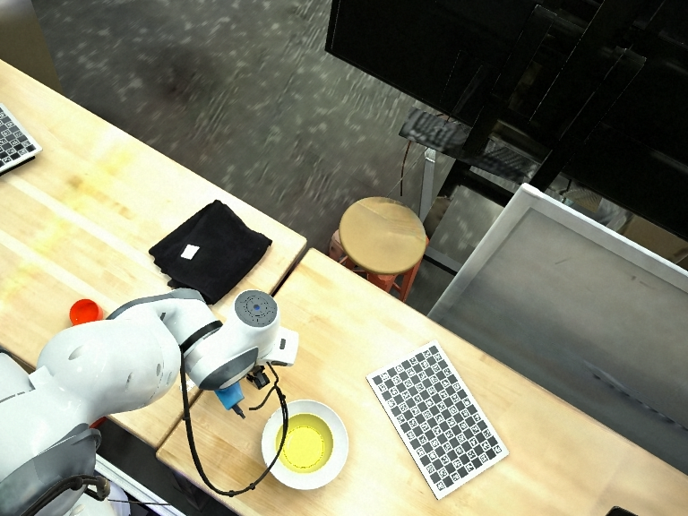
**Which is further off, the surface at column 434, row 414 or the surface at column 598, row 417? Answer in a sentence.**
That would be the surface at column 598, row 417.

**What depth would a depth sensor at the camera report for the black folded cloth seen at column 212, row 253? (Unit: feet) Tell me briefly.**
4.5 feet or so.

**Looking at this photo, would you say the surface at column 348, row 227 is nearer to the camera than the surface at column 42, row 192? Answer yes or no.**
No.

**Give me the direct distance from the black folded cloth seen at column 212, row 253 to the surface at column 168, row 216. (Unit: feet) Answer in a sentence.**
It comes to 0.6 feet.

**Compute the depth of the surface at column 168, row 216 in camera coordinates. (Unit: feet) Tell me briefly.**
Estimated at 4.8 feet.

